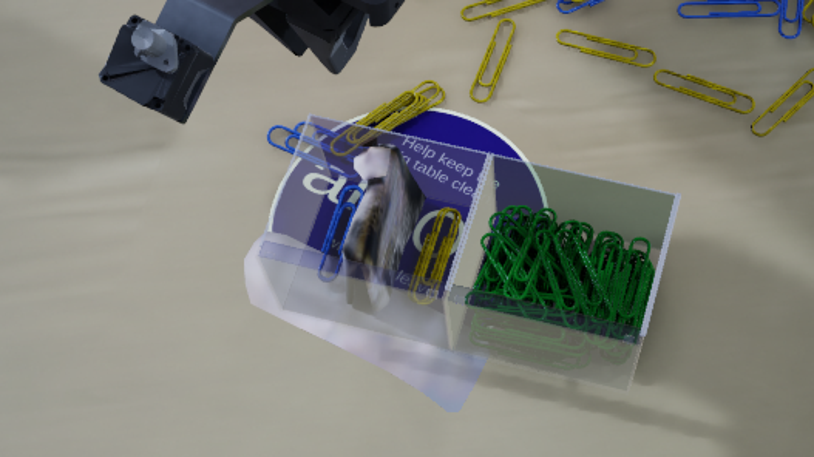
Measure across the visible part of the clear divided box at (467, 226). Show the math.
True span ≈ 8.8 cm
Opposite edges: (438, 349), (485, 153)
Span in the image = √((485 - 438)² + (349 - 153)²) = 202 px
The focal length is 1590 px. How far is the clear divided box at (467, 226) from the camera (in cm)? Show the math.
Depth = focal length × true span / span in the image = 1590 × 8.8 / 202 = 69.3 cm
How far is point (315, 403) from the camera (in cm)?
69.4
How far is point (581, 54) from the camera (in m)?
0.770
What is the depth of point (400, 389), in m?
0.696
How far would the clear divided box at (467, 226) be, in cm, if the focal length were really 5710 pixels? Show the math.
Depth = focal length × true span / span in the image = 5710 × 8.8 / 202 = 248.8 cm
